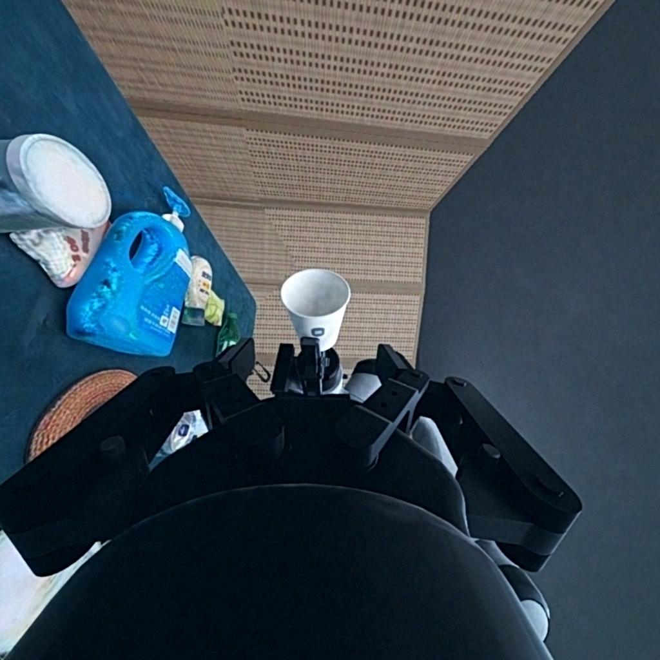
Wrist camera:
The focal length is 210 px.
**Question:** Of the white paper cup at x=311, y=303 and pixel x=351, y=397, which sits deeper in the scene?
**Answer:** pixel x=351, y=397

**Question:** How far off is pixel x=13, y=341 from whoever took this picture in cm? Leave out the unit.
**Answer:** 21.7

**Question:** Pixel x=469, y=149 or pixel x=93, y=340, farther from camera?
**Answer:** pixel x=469, y=149

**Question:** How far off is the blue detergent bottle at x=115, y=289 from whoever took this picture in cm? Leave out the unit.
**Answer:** 26.2

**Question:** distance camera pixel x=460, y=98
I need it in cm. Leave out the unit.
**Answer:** 72.5

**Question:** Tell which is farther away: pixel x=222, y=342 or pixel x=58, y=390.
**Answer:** pixel x=222, y=342

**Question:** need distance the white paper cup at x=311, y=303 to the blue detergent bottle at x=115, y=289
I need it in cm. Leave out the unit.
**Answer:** 24.3

